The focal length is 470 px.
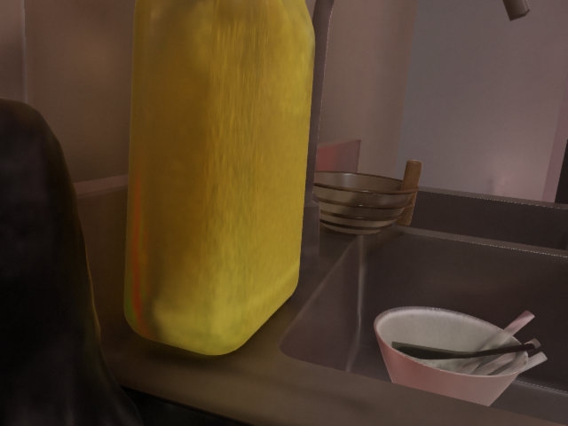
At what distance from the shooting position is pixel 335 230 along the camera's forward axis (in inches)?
25.79

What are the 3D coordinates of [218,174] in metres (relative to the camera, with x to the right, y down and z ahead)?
(-0.037, -0.022, 0.270)

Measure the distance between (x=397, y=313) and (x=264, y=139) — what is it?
0.429 metres

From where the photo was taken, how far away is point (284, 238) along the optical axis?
0.345m

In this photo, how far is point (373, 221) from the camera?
620 millimetres

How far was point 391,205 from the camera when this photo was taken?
23.98 inches

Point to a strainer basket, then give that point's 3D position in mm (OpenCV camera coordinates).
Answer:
(366, 201), at (105, -15, 600)

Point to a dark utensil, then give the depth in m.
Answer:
(431, 353), 0.573 m

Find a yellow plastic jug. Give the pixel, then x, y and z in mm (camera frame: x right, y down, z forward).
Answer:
[243, 188], at (-23, -14, 276)

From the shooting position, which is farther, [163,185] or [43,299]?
[163,185]

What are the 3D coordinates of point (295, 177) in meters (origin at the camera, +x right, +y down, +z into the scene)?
(0.009, -0.026, 0.352)

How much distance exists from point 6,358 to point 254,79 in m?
0.179

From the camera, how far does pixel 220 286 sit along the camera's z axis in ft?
0.928

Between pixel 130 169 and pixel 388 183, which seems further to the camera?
pixel 388 183

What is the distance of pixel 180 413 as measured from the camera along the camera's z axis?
0.257 meters

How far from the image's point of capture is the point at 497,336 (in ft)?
1.928

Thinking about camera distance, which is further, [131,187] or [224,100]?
[131,187]

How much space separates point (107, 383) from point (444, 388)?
384 mm

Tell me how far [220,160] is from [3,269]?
0.408 ft

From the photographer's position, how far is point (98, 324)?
241mm
